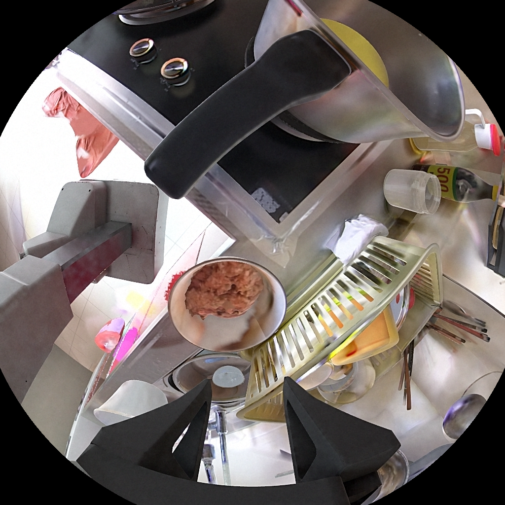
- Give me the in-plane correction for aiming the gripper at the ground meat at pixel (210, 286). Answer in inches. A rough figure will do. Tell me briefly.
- Just 3 in to the left and 0 in up.
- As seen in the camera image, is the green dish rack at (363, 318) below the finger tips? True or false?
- False.
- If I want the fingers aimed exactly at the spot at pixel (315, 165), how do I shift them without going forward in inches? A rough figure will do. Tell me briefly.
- Roughly 4 in to the right and 9 in up.
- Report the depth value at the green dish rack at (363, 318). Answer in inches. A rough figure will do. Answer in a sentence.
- That's 8 in.
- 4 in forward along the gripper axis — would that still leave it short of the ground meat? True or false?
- True.
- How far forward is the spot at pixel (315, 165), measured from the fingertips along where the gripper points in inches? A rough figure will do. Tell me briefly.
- Still 8 in.
